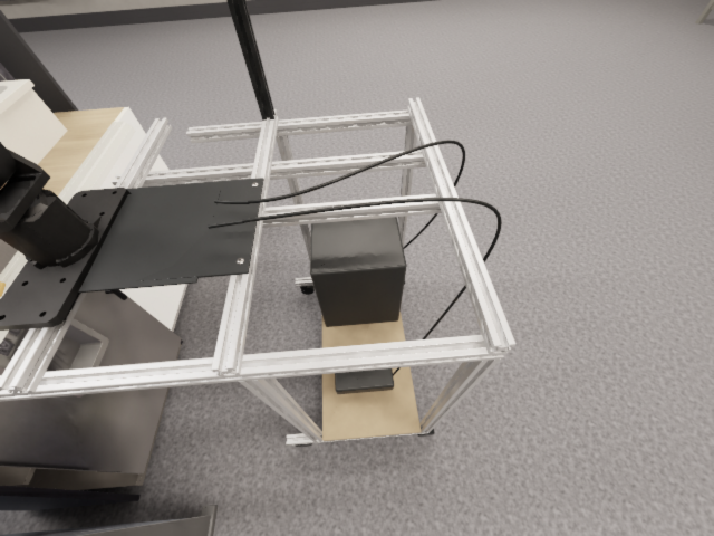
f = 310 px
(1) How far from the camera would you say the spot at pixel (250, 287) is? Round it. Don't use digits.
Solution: Thirteen inches
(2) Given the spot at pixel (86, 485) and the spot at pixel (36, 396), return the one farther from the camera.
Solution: The spot at pixel (86, 485)
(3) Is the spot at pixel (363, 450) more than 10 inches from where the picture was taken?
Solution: Yep
